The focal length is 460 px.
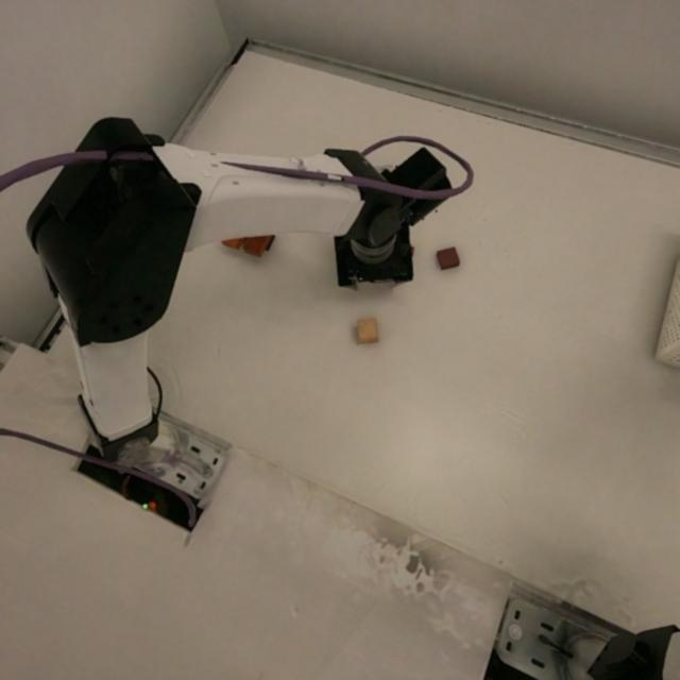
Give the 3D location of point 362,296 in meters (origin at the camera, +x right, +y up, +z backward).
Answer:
(0.036, 0.068, -0.726)

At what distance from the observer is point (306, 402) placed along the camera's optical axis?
67.7 cm

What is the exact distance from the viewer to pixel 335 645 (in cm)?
56.9

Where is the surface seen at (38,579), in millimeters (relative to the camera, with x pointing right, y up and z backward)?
(-410, -326, -622)

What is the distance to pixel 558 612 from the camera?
588 millimetres

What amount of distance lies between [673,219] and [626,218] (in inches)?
2.76

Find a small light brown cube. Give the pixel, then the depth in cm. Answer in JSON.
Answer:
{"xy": [367, 334], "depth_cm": 67.3}

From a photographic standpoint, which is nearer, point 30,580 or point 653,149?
point 30,580

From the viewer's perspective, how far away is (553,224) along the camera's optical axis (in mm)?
741

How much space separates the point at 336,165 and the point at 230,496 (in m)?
0.462

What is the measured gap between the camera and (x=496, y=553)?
1.941 feet

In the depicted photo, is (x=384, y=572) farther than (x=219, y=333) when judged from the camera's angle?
No

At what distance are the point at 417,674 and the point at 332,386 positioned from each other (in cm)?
37.4

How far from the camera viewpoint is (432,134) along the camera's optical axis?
0.819 metres

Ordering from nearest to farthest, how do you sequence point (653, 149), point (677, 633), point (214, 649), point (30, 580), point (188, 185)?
point (188, 185) < point (677, 633) < point (214, 649) < point (30, 580) < point (653, 149)

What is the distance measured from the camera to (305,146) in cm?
83.4

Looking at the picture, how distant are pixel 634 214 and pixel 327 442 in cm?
60.8

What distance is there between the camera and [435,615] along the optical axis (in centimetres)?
57.1
